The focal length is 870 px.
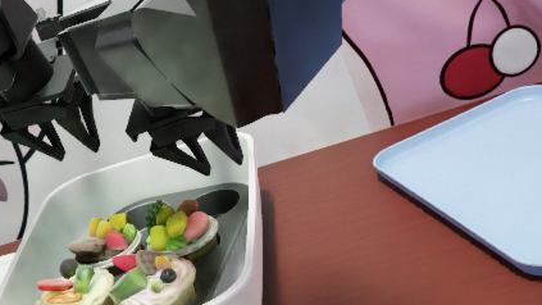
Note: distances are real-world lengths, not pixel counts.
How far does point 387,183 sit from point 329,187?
67 mm

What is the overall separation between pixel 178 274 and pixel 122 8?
27.9 cm

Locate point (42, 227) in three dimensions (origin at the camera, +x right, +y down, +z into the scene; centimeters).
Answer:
(-24.3, 8.0, 92.0)

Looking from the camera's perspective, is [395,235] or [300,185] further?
[300,185]

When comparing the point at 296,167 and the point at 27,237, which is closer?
the point at 27,237

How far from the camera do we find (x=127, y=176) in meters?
0.989

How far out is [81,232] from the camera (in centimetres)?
99.0

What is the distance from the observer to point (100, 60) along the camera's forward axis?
0.674 m

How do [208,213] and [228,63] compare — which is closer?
[228,63]

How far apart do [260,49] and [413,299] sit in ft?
1.083

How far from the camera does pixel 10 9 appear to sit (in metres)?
0.794

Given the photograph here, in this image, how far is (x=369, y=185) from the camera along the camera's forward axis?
36.24 inches

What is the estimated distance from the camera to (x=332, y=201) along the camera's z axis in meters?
0.913

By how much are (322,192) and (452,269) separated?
0.231 metres

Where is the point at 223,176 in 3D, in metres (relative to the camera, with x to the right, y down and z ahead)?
(-0.054, 0.027, 0.984)

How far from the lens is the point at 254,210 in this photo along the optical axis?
778mm

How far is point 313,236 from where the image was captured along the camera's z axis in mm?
860
